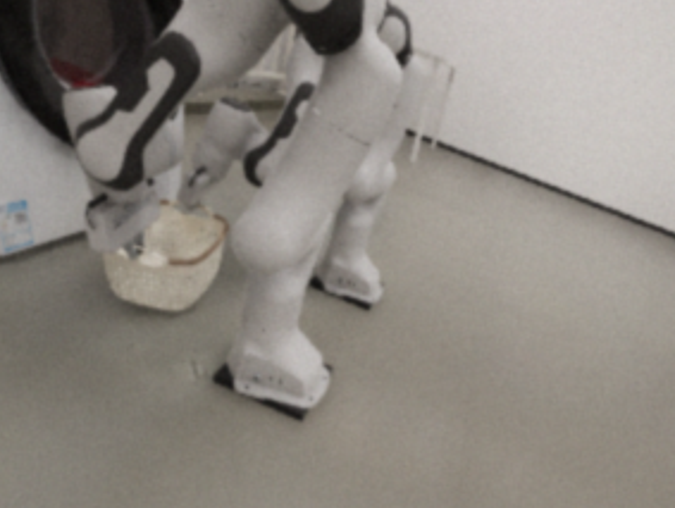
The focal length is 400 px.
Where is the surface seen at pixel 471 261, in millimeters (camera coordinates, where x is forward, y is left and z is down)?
(1821, -633, 56)

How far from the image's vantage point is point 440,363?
105.0 centimetres

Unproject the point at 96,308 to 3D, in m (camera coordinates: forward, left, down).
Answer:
(0.926, 0.529, 0.138)

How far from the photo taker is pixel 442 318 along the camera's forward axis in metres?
1.28

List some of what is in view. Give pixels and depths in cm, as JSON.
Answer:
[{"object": "cream basket", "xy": [165, 268], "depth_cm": 88.7}]

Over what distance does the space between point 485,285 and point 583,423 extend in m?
0.73

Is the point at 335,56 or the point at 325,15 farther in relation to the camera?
the point at 335,56

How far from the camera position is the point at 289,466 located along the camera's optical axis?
0.66 m

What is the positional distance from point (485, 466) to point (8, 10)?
123.0cm

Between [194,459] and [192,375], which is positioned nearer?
[194,459]

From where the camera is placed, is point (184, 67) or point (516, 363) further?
point (516, 363)

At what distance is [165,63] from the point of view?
599 millimetres

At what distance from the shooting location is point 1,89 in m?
0.88

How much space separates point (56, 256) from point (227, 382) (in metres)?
0.60

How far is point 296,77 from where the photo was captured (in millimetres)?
973

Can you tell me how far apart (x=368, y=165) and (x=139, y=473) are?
824mm

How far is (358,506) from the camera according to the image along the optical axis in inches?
24.31

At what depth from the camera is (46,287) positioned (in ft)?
3.12
